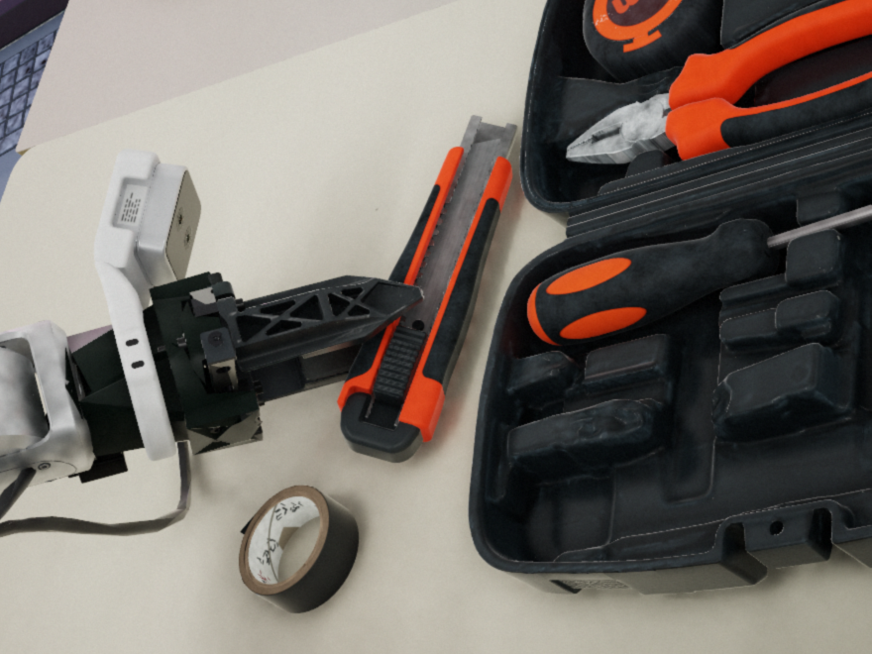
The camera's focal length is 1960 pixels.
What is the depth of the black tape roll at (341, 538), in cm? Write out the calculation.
Actual size: about 4.6 cm
Opposite edges: (264, 599), (330, 497)
Size in pixels = sqrt((330 - 264)^2 + (599 - 497)^2) = 121 px
Distance = focal length * actual size / size in pixels = 1960 * 4.6 / 121 = 74.5 cm
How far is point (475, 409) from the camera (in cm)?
75.2
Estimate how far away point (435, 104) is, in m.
0.863
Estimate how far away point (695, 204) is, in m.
0.684
